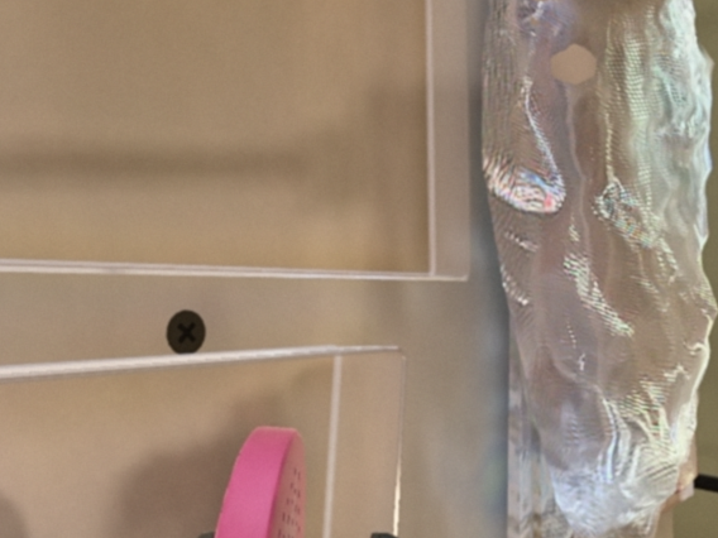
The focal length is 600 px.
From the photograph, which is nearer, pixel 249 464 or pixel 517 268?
pixel 249 464

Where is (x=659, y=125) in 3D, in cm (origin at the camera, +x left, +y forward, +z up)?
(-11.4, 24.9, 5.5)

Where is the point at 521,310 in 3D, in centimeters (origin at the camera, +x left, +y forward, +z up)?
(-4.4, 17.2, -1.2)

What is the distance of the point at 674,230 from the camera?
237 millimetres

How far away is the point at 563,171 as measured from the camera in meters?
0.19

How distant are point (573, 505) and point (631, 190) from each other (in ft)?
0.38

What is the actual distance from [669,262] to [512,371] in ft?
0.27

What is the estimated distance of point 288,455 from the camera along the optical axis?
0.09m

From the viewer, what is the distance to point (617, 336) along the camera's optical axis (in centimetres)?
19.0

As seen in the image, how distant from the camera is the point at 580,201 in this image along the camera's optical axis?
0.648 feet

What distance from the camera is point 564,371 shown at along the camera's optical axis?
178 mm

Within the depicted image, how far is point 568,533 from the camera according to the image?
194 millimetres

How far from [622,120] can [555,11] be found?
5.2 centimetres

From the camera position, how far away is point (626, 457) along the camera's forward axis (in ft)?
0.61

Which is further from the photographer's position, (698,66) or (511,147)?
(698,66)

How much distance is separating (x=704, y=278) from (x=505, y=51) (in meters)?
0.13

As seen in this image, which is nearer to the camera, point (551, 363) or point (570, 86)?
point (551, 363)

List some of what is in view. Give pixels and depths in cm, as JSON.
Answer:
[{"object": "clear plastic bag", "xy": [618, 402], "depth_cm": 19.0}]
